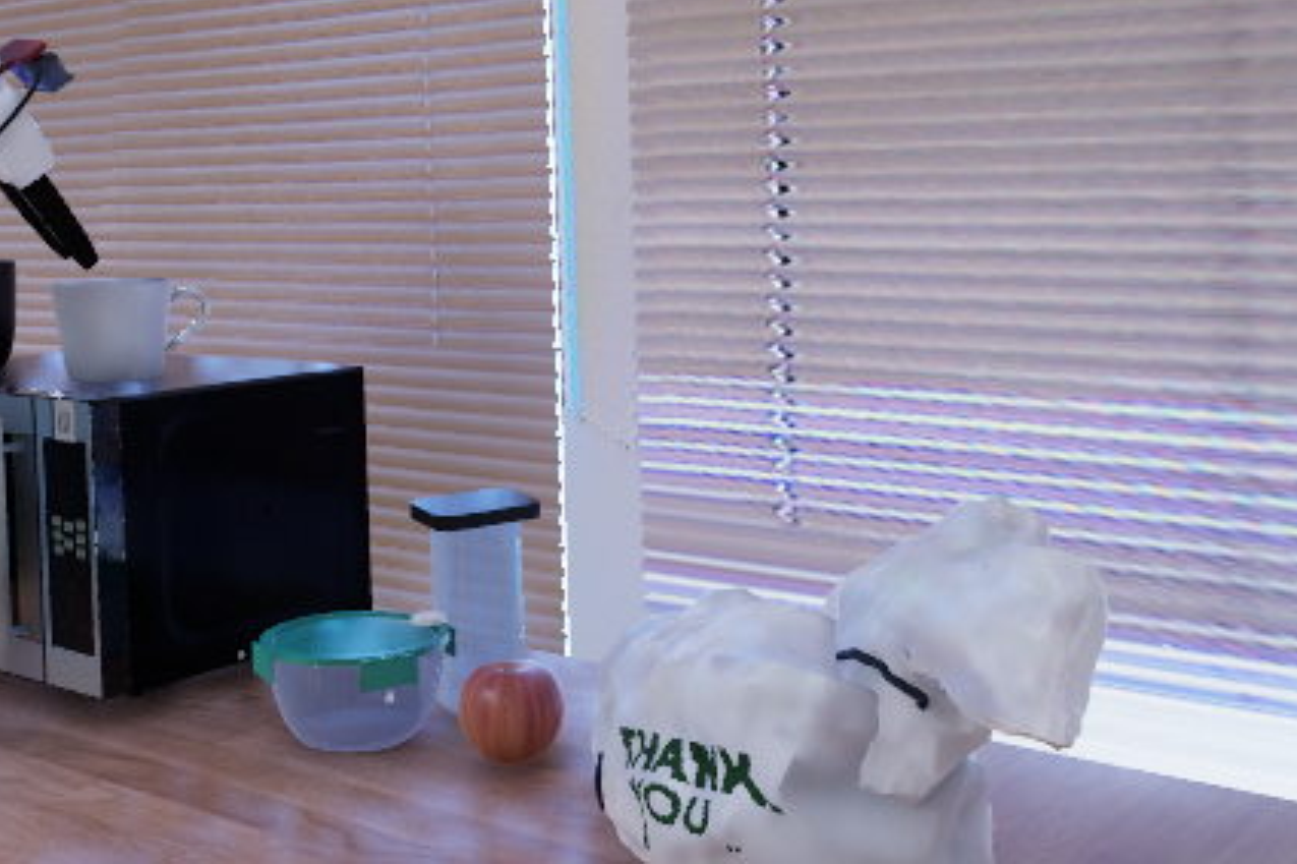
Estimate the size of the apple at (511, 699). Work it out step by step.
Real size ~ 7.4 cm
Edge pixels: (511, 660), (511, 765)
Size in pixels = 765 - 660 = 105 px
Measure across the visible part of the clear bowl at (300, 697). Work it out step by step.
Real size ~ 11.4 cm
Edge pixels: (281, 709), (436, 695)
Size in pixels = sqrt((436 - 281)**2 + (709 - 695)**2) = 156 px
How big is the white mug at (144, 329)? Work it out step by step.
Real size ~ 12.1 cm
Edge pixels: (57, 329), (197, 329)
Size in pixels = 197 - 57 = 140 px
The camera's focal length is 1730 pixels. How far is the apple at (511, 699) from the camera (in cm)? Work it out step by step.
Depth = focal length * real size / size in pixels = 1730 * 7.4 / 105 = 121.9 cm
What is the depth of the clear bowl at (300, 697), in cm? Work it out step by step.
Depth = focal length * real size / size in pixels = 1730 * 11.4 / 156 = 126.4 cm
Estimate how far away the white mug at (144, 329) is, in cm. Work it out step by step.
Depth = focal length * real size / size in pixels = 1730 * 12.1 / 140 = 149.5 cm
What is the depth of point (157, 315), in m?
1.487
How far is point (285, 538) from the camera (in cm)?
150.5
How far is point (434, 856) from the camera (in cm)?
106.9
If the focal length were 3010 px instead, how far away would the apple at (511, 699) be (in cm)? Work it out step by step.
Depth = focal length * real size / size in pixels = 3010 * 7.4 / 105 = 212.1 cm
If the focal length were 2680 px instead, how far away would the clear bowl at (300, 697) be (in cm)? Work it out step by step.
Depth = focal length * real size / size in pixels = 2680 * 11.4 / 156 = 195.8 cm
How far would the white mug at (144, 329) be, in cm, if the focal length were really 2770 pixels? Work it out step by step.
Depth = focal length * real size / size in pixels = 2770 * 12.1 / 140 = 239.4 cm
